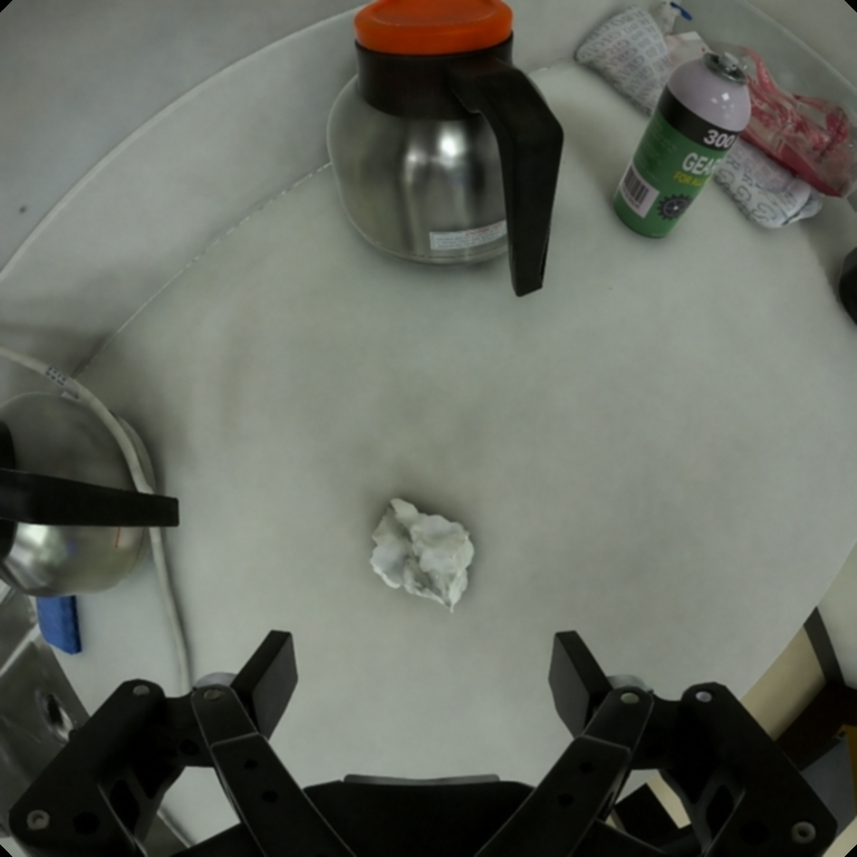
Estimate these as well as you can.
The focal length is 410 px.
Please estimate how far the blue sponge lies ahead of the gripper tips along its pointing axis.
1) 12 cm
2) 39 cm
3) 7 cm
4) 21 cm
1
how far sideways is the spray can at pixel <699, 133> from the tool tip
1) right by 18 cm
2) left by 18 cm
1
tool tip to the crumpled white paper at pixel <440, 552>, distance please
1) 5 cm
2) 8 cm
2
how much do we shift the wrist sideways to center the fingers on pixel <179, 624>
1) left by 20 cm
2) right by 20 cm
1
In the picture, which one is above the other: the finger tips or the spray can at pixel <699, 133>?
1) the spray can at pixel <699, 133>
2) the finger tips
1
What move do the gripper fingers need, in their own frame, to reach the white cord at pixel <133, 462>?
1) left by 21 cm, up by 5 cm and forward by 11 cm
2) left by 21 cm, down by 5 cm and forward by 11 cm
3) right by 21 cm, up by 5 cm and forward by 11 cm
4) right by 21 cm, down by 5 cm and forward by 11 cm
1
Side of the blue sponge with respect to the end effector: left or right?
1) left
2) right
1
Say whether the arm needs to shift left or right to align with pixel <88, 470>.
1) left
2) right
1
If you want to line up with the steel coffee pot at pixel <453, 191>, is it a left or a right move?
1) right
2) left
1
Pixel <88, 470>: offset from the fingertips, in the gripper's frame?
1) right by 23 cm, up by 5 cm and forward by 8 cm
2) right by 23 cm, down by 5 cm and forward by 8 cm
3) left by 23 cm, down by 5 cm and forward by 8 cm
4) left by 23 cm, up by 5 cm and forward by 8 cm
4
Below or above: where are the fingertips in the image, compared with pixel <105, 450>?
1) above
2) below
2
